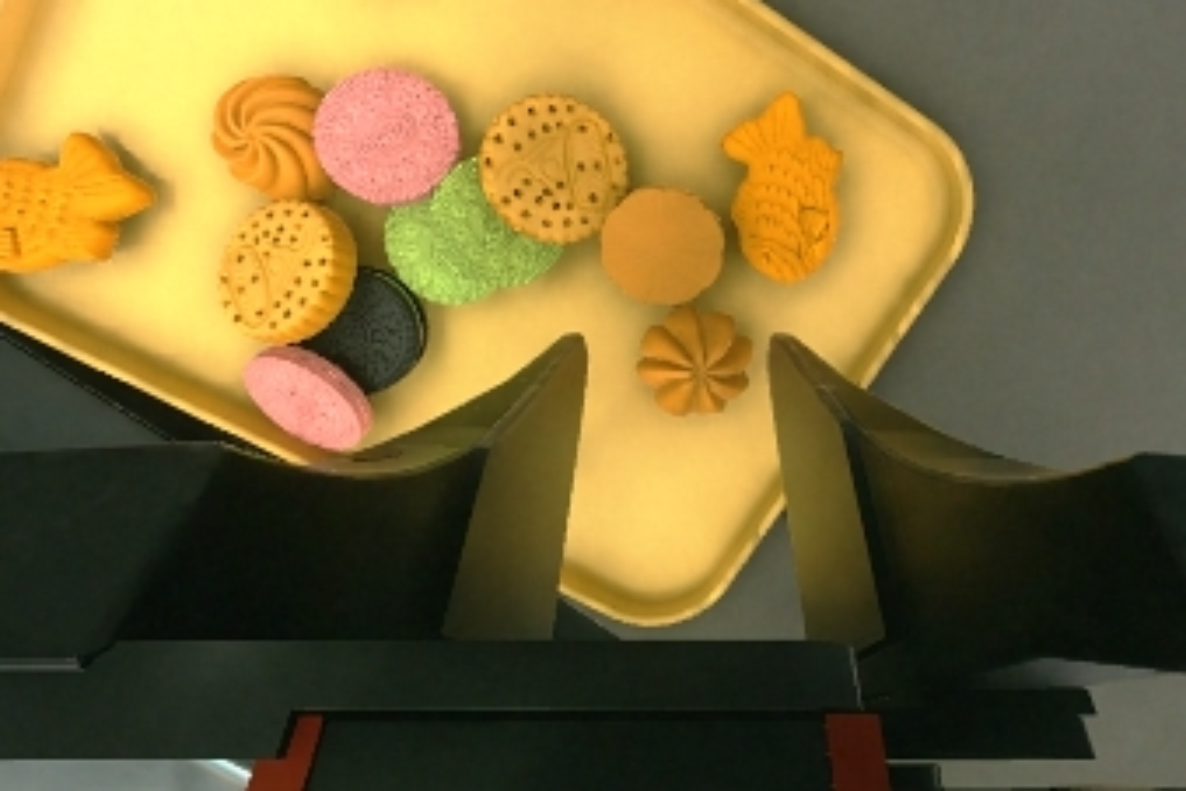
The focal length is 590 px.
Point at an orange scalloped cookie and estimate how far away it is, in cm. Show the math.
Position in the image: (687, 365)
Edges: (654, 396), (734, 330)
Size in pixels = sqrt((734 - 654)^2 + (396 - 330)^2) = 104 px
Physical size ≈ 4.0 cm
Distance from the camera = focal length * physical size / size in pixels = 590 * 4.0 / 104 = 22.7 cm
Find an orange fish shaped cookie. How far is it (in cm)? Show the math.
Position in the image: (61, 204)
Edges: (30, 161), (67, 262)
Size in pixels = sqrt((67 - 30)^2 + (262 - 161)^2) = 108 px
Physical size ≈ 3.4 cm
Distance from the camera = focal length * physical size / size in pixels = 590 * 3.4 / 108 = 18.6 cm
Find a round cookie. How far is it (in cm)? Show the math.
Position in the image: (659, 260)
Edges: (602, 245), (723, 245)
Size in pixels = 723 - 602 = 121 px
Physical size ≈ 4.1 cm
Distance from the camera = focal length * physical size / size in pixels = 590 * 4.1 / 121 = 20.0 cm
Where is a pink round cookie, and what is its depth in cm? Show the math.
Position in the image: (281, 376)
Edges: (262, 350), (356, 444)
Size in pixels = sqrt((356 - 262)^2 + (444 - 350)^2) = 133 px
Physical size ≈ 4.4 cm
Distance from the camera = focal length * physical size / size in pixels = 590 * 4.4 / 133 = 19.5 cm
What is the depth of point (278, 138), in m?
0.19
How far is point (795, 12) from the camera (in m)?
0.21
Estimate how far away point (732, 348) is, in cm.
22.0
